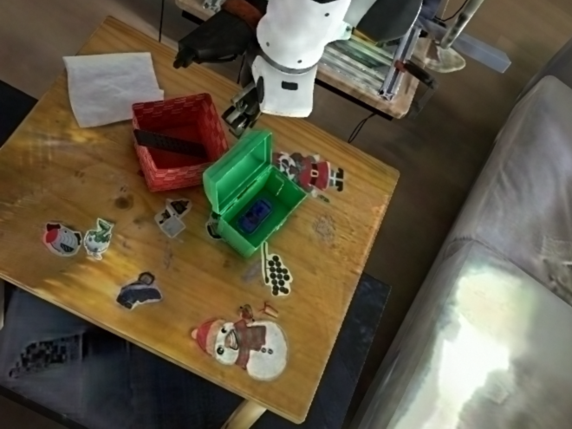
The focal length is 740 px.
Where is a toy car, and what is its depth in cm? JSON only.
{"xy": [248, 227], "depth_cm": 120.3}
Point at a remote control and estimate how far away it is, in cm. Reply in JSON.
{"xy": [162, 142], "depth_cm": 115.6}
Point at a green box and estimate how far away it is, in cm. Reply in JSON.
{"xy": [239, 169], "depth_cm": 119.6}
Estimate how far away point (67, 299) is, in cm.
107.3
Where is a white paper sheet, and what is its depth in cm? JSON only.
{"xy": [96, 100], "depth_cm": 123.6}
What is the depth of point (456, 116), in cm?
276.3
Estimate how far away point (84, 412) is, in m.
1.507
